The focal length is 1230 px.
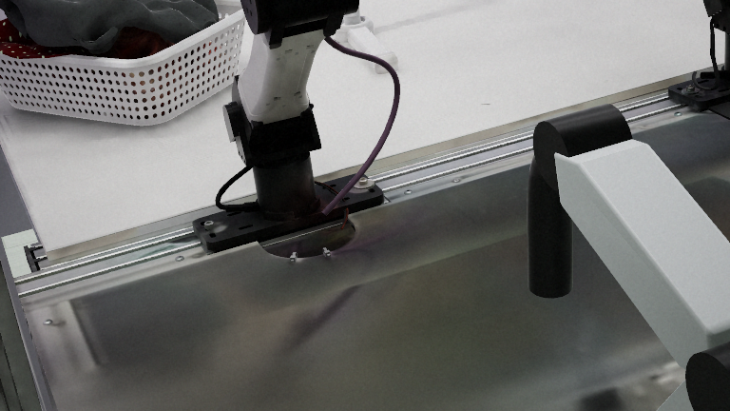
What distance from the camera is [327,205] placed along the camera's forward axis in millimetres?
1267

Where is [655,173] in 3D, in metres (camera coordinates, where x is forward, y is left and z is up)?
(0.639, -0.151, 0.017)

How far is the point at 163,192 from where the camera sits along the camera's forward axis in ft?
4.690

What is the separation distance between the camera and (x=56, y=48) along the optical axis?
63.71 inches

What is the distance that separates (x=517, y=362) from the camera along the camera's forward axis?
1.024 metres

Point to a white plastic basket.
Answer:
(204,36)

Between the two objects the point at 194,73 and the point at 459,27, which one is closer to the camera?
the point at 194,73

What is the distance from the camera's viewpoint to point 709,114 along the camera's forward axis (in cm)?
143.6

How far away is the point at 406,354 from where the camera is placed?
105.4 cm

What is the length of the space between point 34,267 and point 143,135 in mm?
331

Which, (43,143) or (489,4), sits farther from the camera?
(489,4)

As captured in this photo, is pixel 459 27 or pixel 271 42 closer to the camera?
pixel 271 42

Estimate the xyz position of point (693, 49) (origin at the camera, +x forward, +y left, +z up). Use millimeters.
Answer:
(1646, -440, 208)

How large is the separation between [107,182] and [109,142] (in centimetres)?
13.1

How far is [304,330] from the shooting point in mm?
1108

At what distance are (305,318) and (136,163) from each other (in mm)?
480

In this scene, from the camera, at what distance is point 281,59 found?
1114 mm

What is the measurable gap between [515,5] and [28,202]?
0.843 metres
